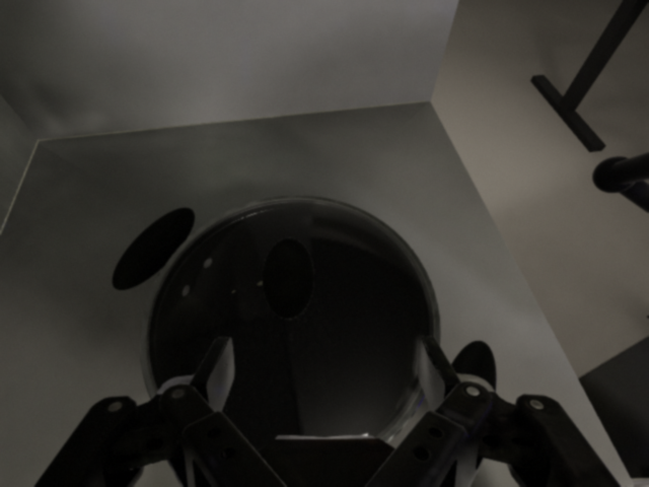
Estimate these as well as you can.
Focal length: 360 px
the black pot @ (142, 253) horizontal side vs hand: Left
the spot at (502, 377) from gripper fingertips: 10.6 in
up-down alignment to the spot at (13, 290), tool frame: Down: 2.6 in
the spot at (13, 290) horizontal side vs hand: Left
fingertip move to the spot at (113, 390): Left: 8.2 in; down: 5.4 in; forward: 5.6 in
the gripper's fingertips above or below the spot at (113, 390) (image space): Above
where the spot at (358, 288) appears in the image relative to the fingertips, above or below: Above
